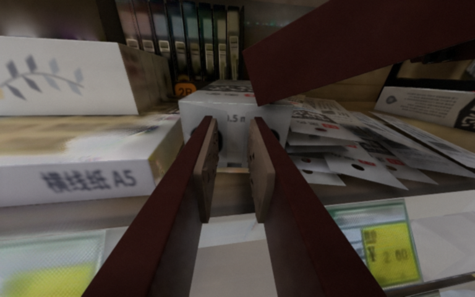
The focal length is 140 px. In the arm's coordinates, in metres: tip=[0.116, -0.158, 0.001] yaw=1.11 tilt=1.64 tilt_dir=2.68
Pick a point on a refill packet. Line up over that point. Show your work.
Refill packet: pixel (304, 115)
Going straight down, the gripper lands at: (232, 179)
Error right in the picture ≈ 0.056 m
Error up in the picture ≈ 0.040 m
Picture right, in the arm's axes = (cos(yaw), sin(yaw)) = (cos(1.11), sin(1.11)) = (0.445, 0.896)
Picture up, in the arm's axes = (-sin(yaw), cos(yaw)) = (-0.896, 0.445)
Move = error right * picture right + error up * picture up = 0.056 * (0.445, 0.896) + 0.040 * (-0.896, 0.445) = (-0.011, 0.068) m
Target = tip + move = (0.116, -0.158) + (-0.011, 0.068) = (0.105, -0.090) m
Distance to move = sqrt((-0.011)^2 + 0.068^2) = 0.069 m
Lined up before moving (within 0.02 m)? 0.069 >= 0.02, so no
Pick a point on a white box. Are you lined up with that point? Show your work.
White box: pixel (102, 73)
Going straight down, the gripper lands at: (232, 179)
Error right in the picture ≈ -0.096 m
Error up in the picture ≈ 0.055 m
Picture right, in the arm's axes = (cos(yaw), sin(yaw)) = (cos(1.11), sin(1.11)) = (0.445, 0.896)
Picture up, in the arm's axes = (-sin(yaw), cos(yaw)) = (-0.896, 0.445)
Move = error right * picture right + error up * picture up = -0.096 * (0.445, 0.896) + 0.055 * (-0.896, 0.445) = (-0.092, -0.062) m
Target = tip + move = (0.116, -0.158) + (-0.092, -0.062) = (0.024, -0.220) m
Distance to move = sqrt((-0.092)^2 + (-0.062)^2) = 0.111 m
Lined up (within 0.02 m)? 0.111 >= 0.02, so no
